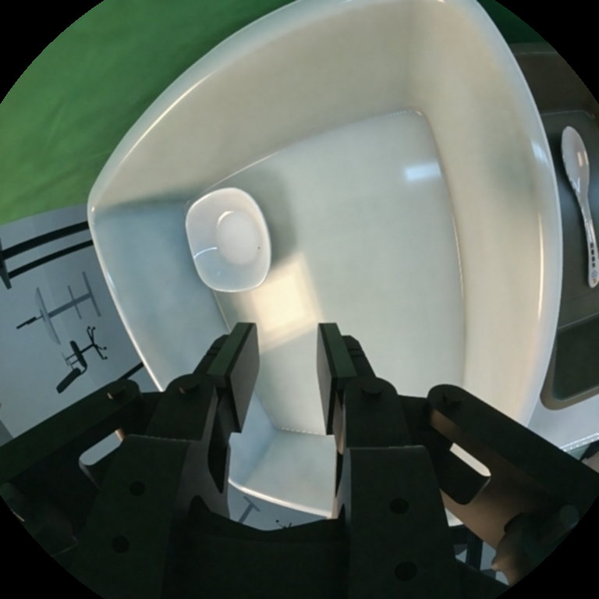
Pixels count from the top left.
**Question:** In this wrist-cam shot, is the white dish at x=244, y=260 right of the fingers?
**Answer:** No

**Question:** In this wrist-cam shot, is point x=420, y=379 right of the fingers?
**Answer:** Yes

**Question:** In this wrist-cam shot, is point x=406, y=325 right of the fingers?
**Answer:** Yes

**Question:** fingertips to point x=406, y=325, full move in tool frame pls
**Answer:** 12.7 cm right, 6.4 cm down, 16.1 cm forward

